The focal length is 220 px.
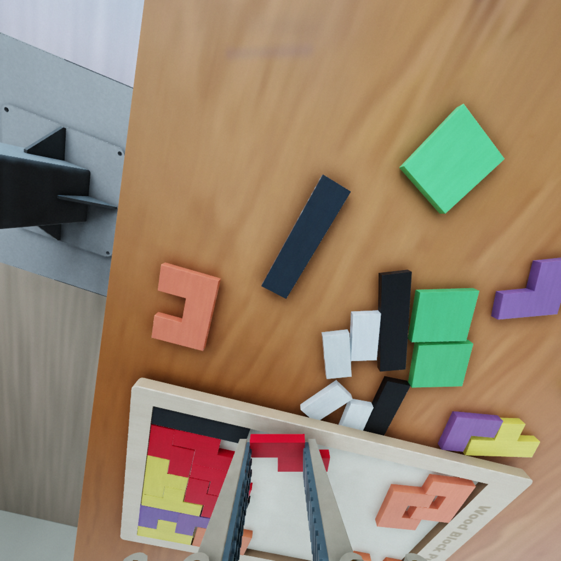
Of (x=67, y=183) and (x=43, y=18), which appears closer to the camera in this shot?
(x=67, y=183)

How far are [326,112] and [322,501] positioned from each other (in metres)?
0.161

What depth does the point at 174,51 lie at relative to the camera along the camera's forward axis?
0.293 feet

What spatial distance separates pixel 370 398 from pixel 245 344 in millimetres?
88

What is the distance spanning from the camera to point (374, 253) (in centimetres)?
11.4

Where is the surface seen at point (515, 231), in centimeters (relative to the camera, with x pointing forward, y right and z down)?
(10.9, 11.5, -2.4)

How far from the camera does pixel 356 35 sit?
87mm

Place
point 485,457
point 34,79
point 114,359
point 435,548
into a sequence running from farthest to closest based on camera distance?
point 34,79 > point 435,548 > point 485,457 > point 114,359

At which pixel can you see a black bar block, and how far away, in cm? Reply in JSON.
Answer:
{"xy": [313, 232], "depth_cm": 10.6}

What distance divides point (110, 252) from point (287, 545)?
2.092ft

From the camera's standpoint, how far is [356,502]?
0.169m

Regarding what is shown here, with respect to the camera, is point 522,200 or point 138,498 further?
point 138,498

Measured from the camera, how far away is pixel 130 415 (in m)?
0.138

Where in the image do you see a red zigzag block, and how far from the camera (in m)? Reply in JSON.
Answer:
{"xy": [288, 454], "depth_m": 0.125}

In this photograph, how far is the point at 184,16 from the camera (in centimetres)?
8.6

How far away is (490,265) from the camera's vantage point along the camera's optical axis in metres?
0.115

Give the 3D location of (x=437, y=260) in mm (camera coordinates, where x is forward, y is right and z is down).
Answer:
(114, 80, -10)

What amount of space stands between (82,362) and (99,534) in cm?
114.1

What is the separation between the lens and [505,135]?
0.316 ft
